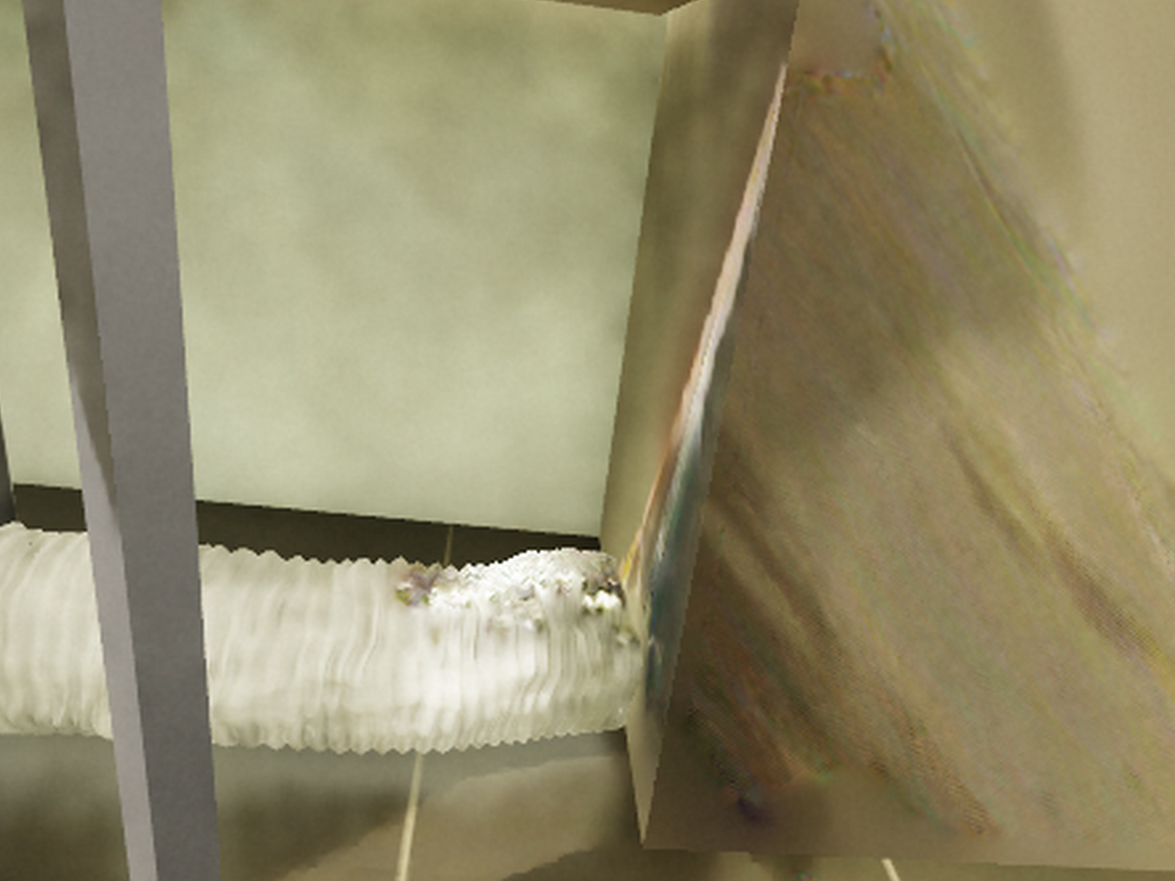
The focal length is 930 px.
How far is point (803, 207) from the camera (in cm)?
67.5
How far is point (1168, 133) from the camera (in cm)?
66.8
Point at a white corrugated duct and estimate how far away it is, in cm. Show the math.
Pixel: (292, 662)
Opposite edges: (419, 751), (421, 564)
Apparent size = √((421 - 419)² + (751 - 564)²) = 187 px
Real size ≈ 19.3 cm
Depth = focal length · real size / apparent size = 930 · 19.3 / 187 = 96.0 cm
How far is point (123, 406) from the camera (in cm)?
46.5
